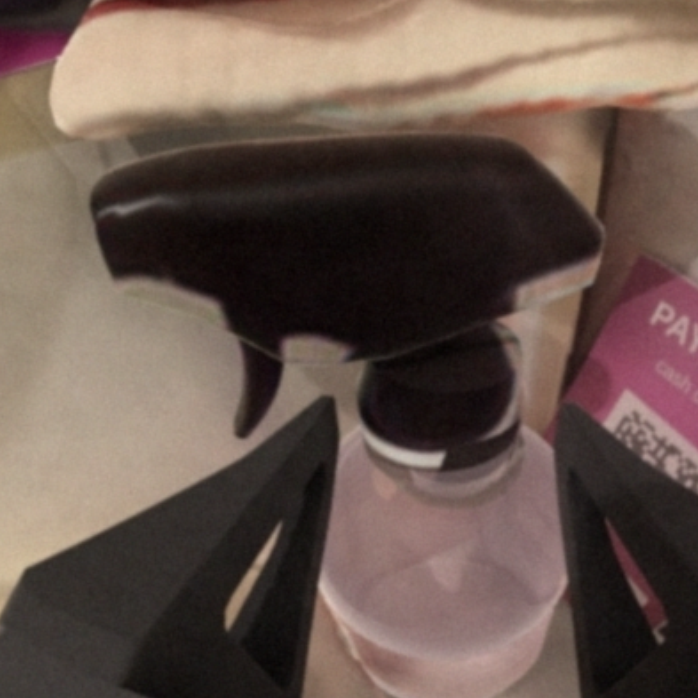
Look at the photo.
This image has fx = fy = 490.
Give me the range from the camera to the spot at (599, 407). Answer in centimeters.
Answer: About 18.0 centimeters.
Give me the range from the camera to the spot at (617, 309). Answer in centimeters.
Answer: About 16.8 centimeters.
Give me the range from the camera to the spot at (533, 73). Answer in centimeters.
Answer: About 7.4 centimeters.
